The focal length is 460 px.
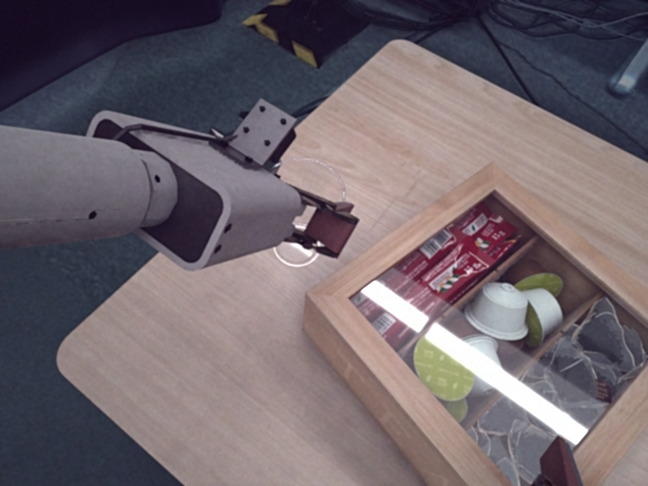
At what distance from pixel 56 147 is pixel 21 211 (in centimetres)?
2.6

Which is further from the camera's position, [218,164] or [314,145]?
[314,145]

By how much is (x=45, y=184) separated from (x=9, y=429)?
1.086m

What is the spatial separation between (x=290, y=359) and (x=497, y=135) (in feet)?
1.265

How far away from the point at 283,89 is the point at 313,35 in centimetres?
30.1

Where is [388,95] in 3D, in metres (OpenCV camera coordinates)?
(0.085, -0.194, 0.609)

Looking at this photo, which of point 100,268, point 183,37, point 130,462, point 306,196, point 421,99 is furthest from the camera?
point 183,37

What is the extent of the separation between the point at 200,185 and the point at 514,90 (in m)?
1.699

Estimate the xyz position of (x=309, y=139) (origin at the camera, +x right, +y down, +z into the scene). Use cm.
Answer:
(-1.7, -12.5, 55.8)

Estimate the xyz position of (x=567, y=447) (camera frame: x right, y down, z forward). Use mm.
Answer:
(143, 120, 272)

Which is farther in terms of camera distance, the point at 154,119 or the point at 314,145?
the point at 154,119

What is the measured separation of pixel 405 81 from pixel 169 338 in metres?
0.443

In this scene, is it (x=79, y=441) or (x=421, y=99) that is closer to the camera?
(x=421, y=99)

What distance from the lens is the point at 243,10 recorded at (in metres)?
1.759

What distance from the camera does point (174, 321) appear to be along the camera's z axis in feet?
1.410

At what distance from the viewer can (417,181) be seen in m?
0.539

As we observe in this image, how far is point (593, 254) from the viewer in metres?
0.402

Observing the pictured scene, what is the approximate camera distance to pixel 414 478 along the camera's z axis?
0.379 metres

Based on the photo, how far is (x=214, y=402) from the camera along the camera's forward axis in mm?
396

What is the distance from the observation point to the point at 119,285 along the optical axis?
3.784 feet

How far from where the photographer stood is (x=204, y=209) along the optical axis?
203 millimetres

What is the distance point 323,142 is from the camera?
0.558 metres

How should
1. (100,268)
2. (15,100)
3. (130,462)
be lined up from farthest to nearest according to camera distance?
(15,100), (100,268), (130,462)
